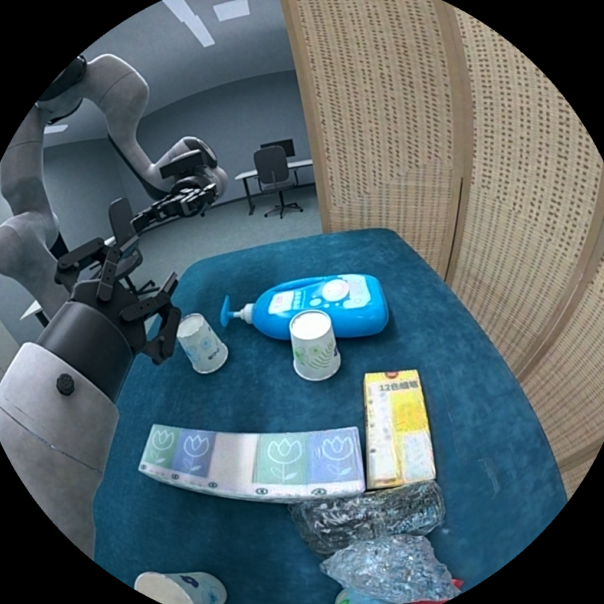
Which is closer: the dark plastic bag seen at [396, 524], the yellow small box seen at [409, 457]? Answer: The dark plastic bag.
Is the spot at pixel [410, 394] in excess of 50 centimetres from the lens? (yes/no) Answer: No.
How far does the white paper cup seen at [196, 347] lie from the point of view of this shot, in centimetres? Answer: Roughly 32.2 centimetres.
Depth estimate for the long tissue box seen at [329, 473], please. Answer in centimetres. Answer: Roughly 17.6 centimetres.
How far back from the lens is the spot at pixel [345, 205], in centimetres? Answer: Roughly 68.0 centimetres.
